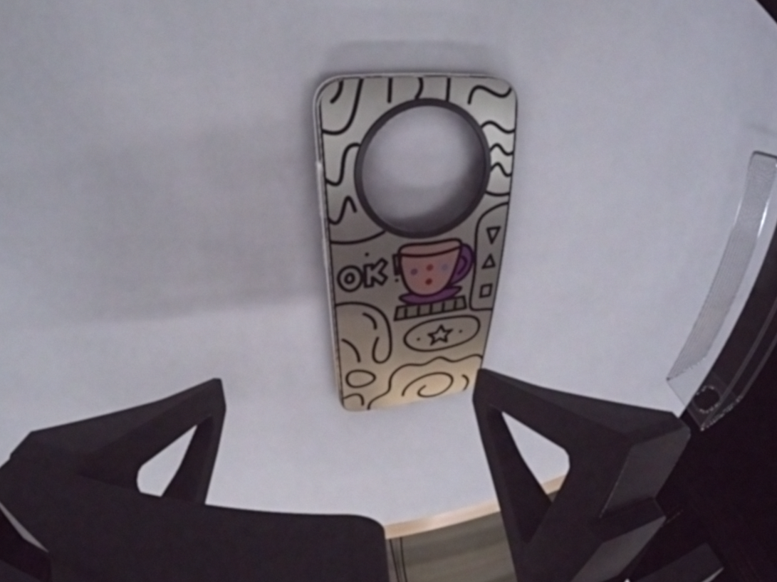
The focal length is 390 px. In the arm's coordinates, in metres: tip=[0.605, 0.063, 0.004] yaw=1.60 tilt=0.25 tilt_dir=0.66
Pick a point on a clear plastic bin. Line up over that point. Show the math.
Clear plastic bin: at (758, 287)
Going straight down, the gripper lands at: (332, 319)
Offset right in the image ≈ 0.340 m
Offset up in the image ≈ -0.007 m (measured parallel to the ground, though from here the point appears above the landing spot)
Image right, in the arm's axes = (cos(yaw), sin(yaw)) = (cos(1.60), sin(1.60)) = (-0.029, 1.000)
Image up, in the arm's axes = (-sin(yaw), cos(yaw)) = (-1.000, -0.029)
Move = offset right × image right + offset up × image up = 0.340 × (-0.029, 1.000) + (-0.007) × (-1.000, -0.029) = (-0.003, 0.340) m
New position = tip + move = (0.605, 0.063) + (-0.003, 0.340) = (0.602, 0.403) m
Distance to move = √((-0.003)² + 0.340²) = 0.340 m
Lined up to begin with (within 0.02 m)? 0.340 ≥ 0.02, so no
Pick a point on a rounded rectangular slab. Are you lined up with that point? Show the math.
Rounded rectangular slab: at (431, 329)
Going straight down, the gripper lands at: (332, 319)
Offset right in the image ≈ 0.047 m
Offset up in the image ≈ -0.011 m
Image right, in the arm's axes = (cos(yaw), sin(yaw)) = (cos(1.60), sin(1.60)) = (-0.029, 1.000)
Image up, in the arm's axes = (-sin(yaw), cos(yaw)) = (-1.000, -0.029)
Move = offset right × image right + offset up × image up = 0.047 × (-0.029, 1.000) + (-0.011) × (-1.000, -0.029) = (0.010, 0.047) m
New position = tip + move = (0.605, 0.063) + (0.010, 0.047) = (0.615, 0.110) m
Distance to move = √(0.010² + 0.047²) = 0.048 m
Lined up (within 0.02 m)? 0.048 ≥ 0.02, so no
